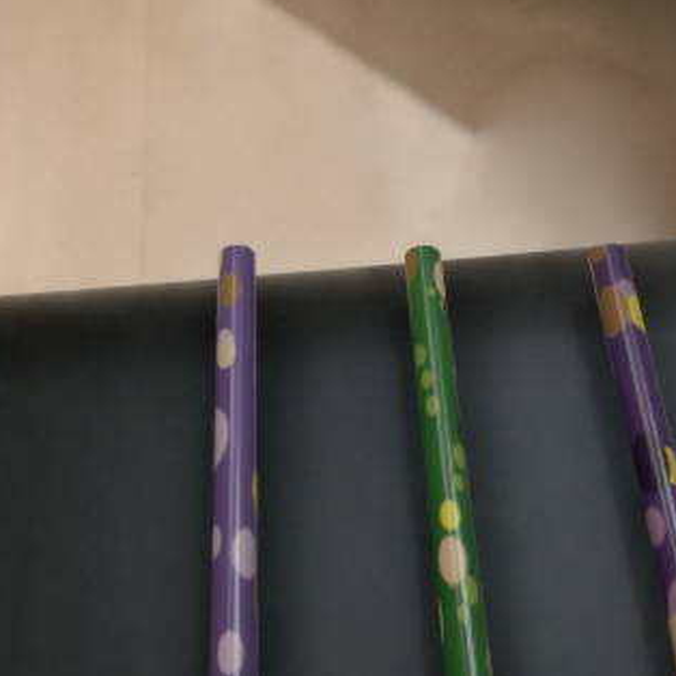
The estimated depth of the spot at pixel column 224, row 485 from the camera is 18 centimetres.
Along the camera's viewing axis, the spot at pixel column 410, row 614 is 18 centimetres out.
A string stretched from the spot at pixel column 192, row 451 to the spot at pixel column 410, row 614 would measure 5 centimetres.
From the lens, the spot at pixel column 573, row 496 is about 20 centimetres away.
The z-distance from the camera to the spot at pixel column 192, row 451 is 20 centimetres.
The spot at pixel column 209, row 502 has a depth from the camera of 19 centimetres.
